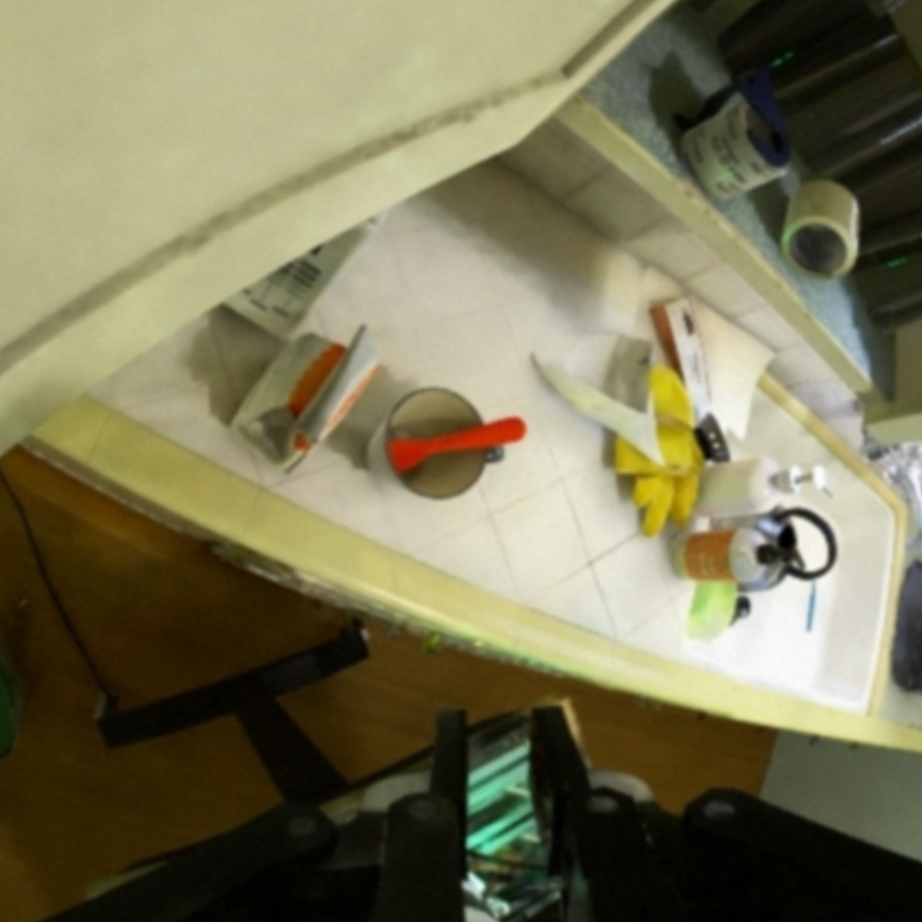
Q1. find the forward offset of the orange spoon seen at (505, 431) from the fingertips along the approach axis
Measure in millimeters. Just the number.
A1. 413

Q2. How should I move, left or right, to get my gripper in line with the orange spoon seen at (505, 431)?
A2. right

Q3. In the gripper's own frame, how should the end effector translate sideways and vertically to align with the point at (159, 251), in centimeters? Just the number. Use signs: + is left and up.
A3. (+9.3, +12.1)

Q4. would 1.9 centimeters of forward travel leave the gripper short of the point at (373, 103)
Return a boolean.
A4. True

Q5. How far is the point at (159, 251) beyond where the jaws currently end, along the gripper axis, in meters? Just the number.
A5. 0.026

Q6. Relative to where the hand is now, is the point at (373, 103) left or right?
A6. left

